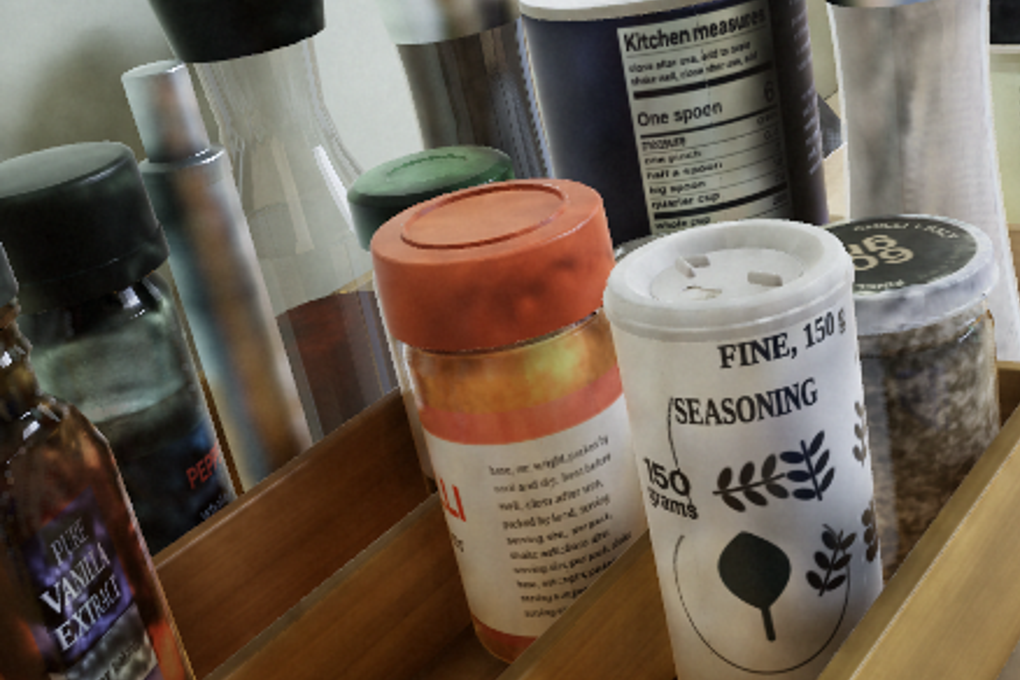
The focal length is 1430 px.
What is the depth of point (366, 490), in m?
0.426
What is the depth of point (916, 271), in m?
0.326
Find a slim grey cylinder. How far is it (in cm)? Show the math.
Position in the image: (224, 245)
Opposite edges: (176, 284), (256, 258)
Size in the image = sqrt((256 - 176)^2 + (284 - 258)^2) = 84 px
Real size ≈ 2.3 cm
Depth = focal length * real size / size in the image = 1430 * 2.3 / 84 = 39.2 cm
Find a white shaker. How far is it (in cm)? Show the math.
Position in the image: (776, 380)
Opposite edges: (647, 512), (870, 473)
Size in the image = sqrt((870 - 647)^2 + (512 - 473)^2) = 226 px
Real size ≈ 4.7 cm
Depth = focal length * real size / size in the image = 1430 * 4.7 / 226 = 29.7 cm
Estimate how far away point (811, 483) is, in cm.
28.2
